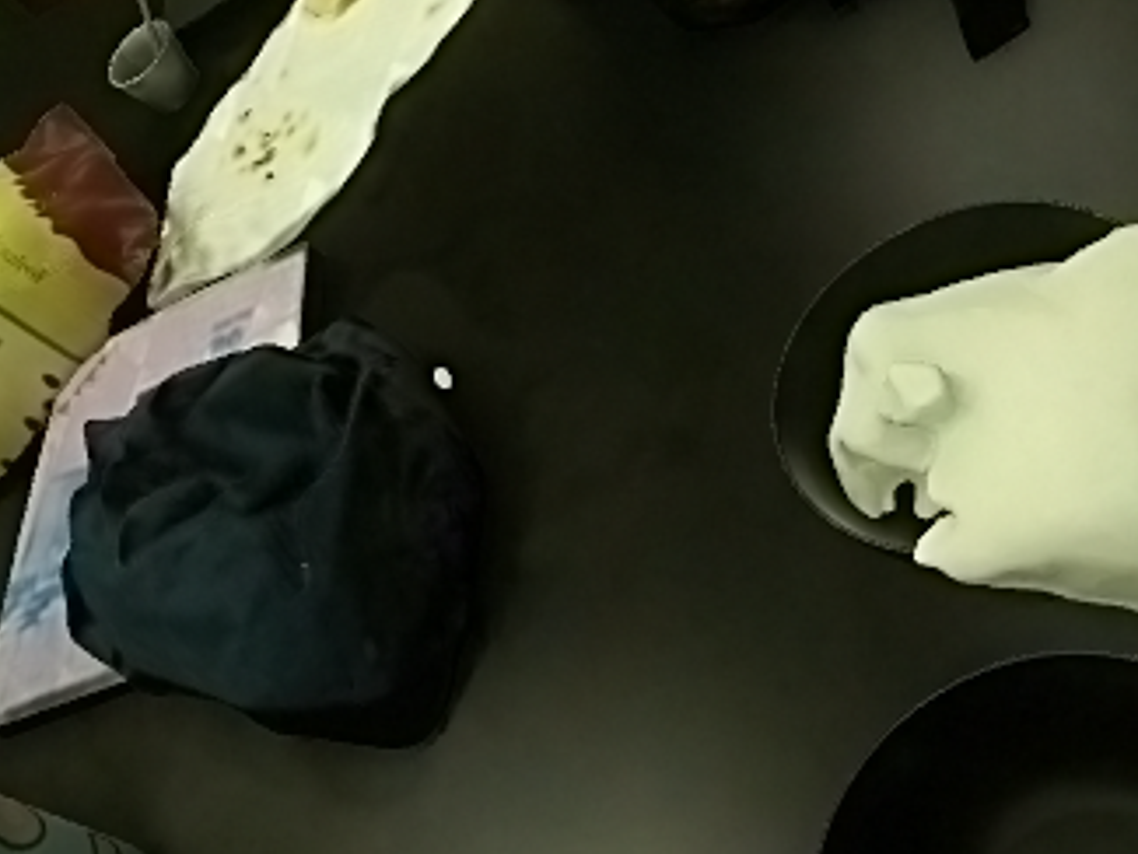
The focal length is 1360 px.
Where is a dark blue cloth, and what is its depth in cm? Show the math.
Position in the image: (281, 554)
Edges: (249, 716), (302, 343)
Apparent size = √((302 − 249)² + (716 − 343)²) = 377 px
Real size ≈ 18.9 cm
Depth = focal length × real size ÷ apparent size = 1360 × 18.9 ÷ 377 = 68.2 cm
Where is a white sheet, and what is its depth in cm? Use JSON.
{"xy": [344, 71], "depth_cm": 100.3}
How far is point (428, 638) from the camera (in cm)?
65.8
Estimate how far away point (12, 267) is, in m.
0.887
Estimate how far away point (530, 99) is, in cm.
88.7
